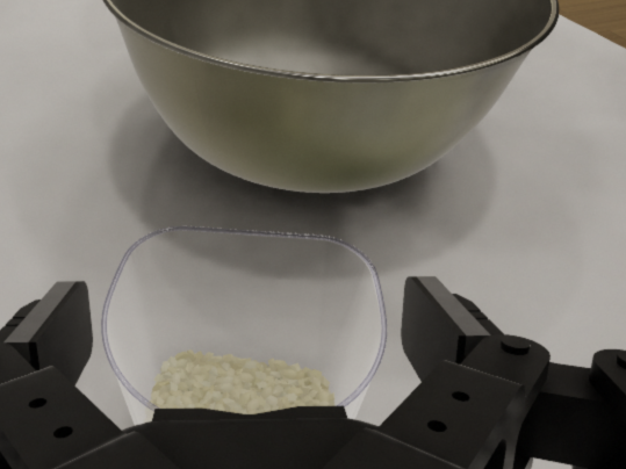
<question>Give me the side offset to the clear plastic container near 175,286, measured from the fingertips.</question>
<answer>0.022m to the left to line up with the clear plastic container near 175,286.</answer>
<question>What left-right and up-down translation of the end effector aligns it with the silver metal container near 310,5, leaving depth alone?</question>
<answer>I'd say 0.046m to the right and 0.106m up.</answer>
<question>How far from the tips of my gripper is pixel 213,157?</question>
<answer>It's 0.121m.</answer>
